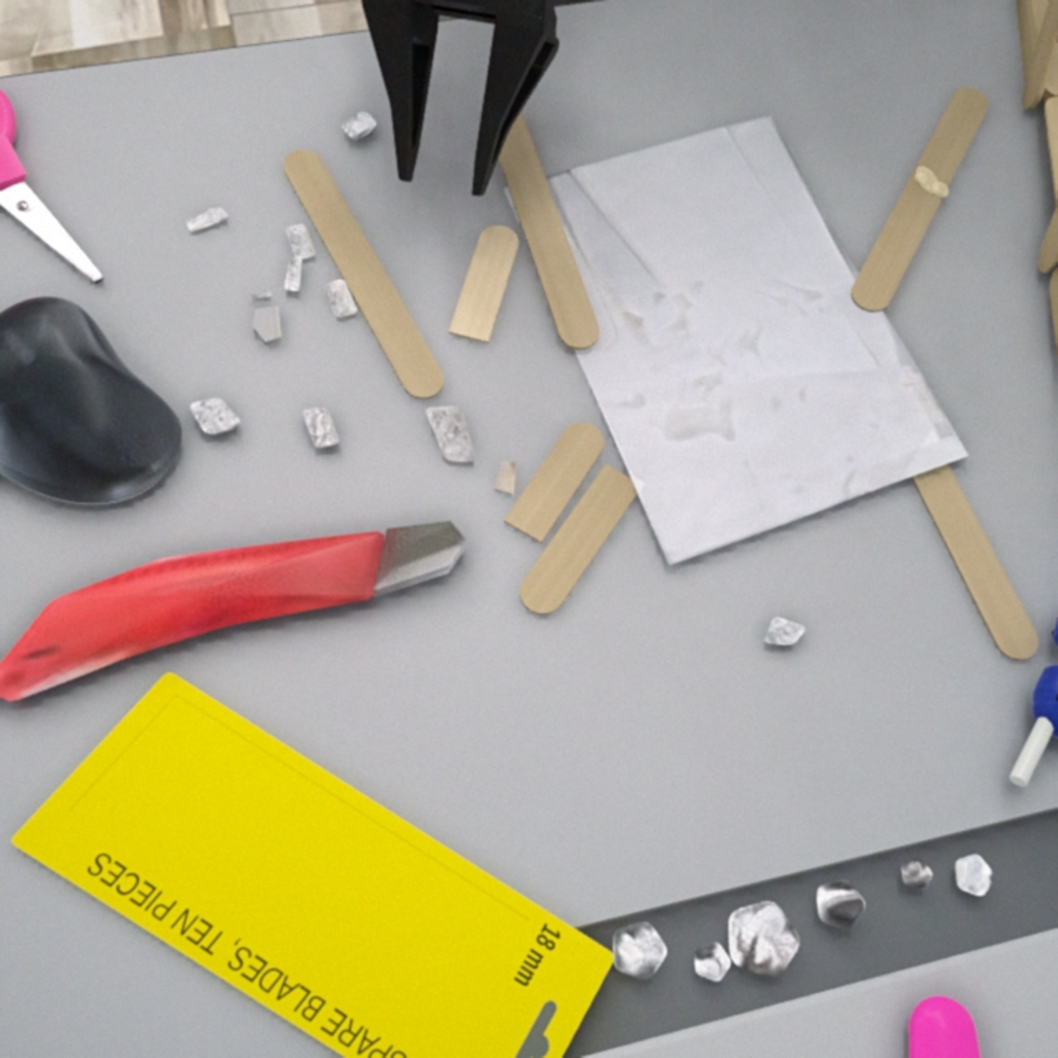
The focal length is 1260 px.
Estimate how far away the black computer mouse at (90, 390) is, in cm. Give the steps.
Actual span ≈ 8.3 cm
Endpoints: (90, 316), (90, 503)
Span in pixels = 503 - 316 = 187 px
Distance = focal length · actual span / span in pixels = 1260 · 8.3 / 187 = 55.9 cm
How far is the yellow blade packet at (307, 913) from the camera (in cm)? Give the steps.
Actual span ≈ 8.2 cm
Endpoints: (254, 998), (378, 803)
Span in pixels = √((378 - 254)² + (998 - 803)²) = 231 px
Distance = focal length · actual span / span in pixels = 1260 · 8.2 / 231 = 44.7 cm
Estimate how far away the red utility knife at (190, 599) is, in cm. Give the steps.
Actual span ≈ 18.3 cm
Endpoints: (9, 652), (454, 524)
Span in pixels = √((454 - 9)² + (652 - 524)²) = 463 px
Distance = focal length · actual span / span in pixels = 1260 · 18.3 / 463 = 49.8 cm
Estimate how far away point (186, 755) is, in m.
0.49
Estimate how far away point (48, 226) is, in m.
0.58
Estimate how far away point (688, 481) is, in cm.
55.5
